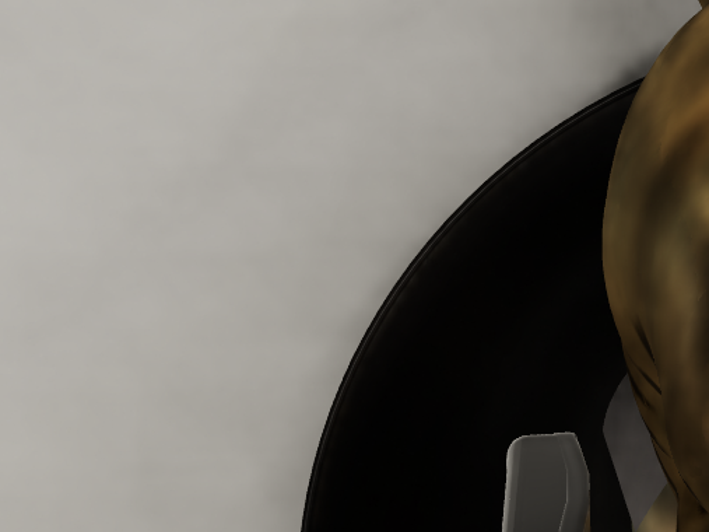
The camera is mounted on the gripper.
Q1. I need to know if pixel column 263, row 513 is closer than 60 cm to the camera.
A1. Yep.

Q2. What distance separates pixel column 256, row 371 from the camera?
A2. The camera is separated from pixel column 256, row 371 by 30.9 cm.

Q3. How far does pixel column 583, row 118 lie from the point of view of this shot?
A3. Seen from the camera, pixel column 583, row 118 lies at a depth of 23.2 cm.

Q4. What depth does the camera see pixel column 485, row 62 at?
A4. From the look of it, pixel column 485, row 62 is 29.8 cm from the camera.

